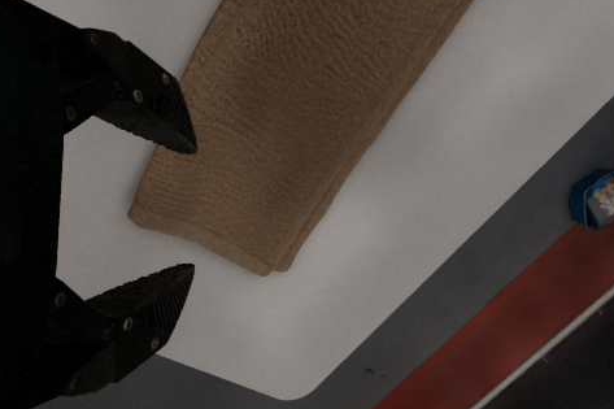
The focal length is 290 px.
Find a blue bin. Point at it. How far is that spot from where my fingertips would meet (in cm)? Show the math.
Where the fingertips would meet: pixel (196, 208), depth ≈ 20.0 cm
Blue bin: pixel (583, 196), depth ≈ 144.0 cm
Ahead = object depth - fingertip depth = 144.0 - 20.0 = 124.0 cm
Right of the fingertips ≈ 150.8 cm
Down from the fingertips ≈ -1.1 cm
Total distance = √(ahead² + right² + down²) = √(124.0² + 150.8² + (-1.1)²) = 195.2 cm
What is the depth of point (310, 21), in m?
0.225
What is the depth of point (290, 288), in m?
0.327
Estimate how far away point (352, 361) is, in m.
1.616
